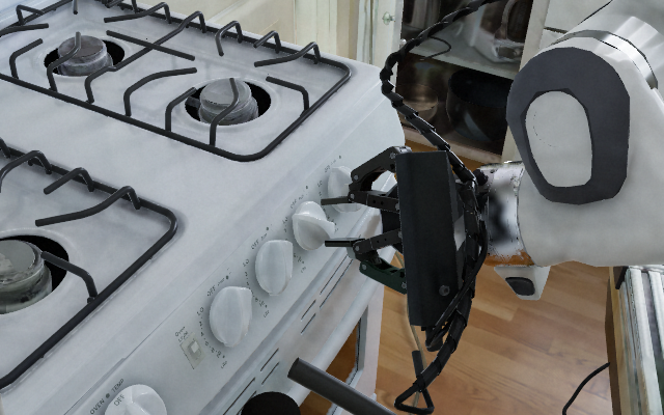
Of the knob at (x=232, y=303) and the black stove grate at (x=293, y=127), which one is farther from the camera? The black stove grate
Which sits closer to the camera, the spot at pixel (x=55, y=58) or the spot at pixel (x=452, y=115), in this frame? The spot at pixel (x=55, y=58)
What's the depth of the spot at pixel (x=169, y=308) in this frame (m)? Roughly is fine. 0.61m
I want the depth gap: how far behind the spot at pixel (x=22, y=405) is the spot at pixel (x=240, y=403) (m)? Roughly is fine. 0.21m
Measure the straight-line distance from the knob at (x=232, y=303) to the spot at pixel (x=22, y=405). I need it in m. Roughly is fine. 0.19m
